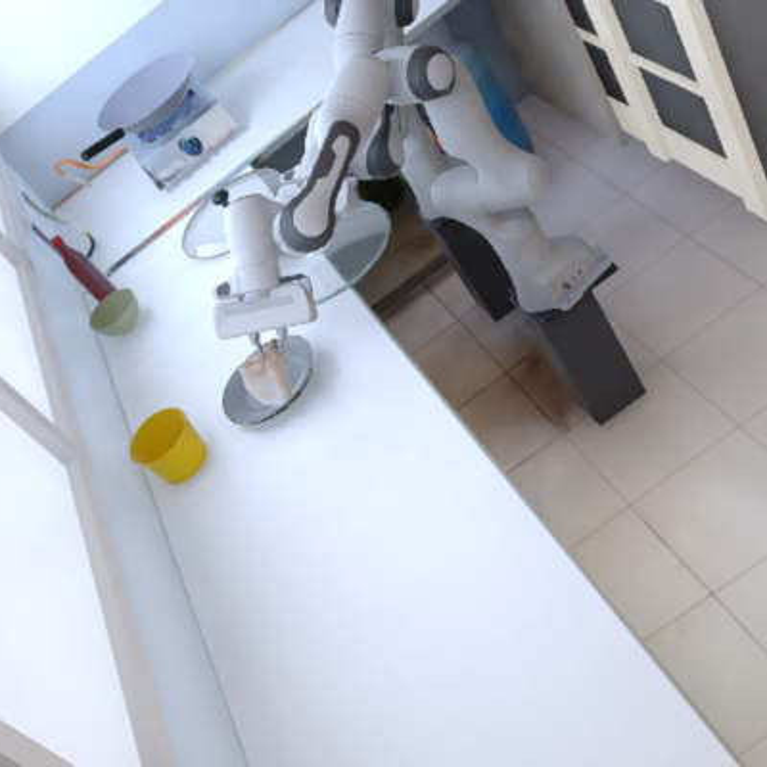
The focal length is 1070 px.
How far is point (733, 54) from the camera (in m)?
2.418
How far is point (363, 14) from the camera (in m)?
2.308
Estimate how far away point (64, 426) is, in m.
1.847
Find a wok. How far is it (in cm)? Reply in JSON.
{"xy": [139, 102], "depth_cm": 320.6}
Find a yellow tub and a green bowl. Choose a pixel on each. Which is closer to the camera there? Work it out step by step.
Yellow tub: pixel (154, 447), depth ≈ 223.0 cm
Green bowl: pixel (117, 309), depth ≈ 273.3 cm
Depths: 223.0 < 273.3
Closer: yellow tub
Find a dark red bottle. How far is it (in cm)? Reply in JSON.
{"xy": [102, 290], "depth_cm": 281.1}
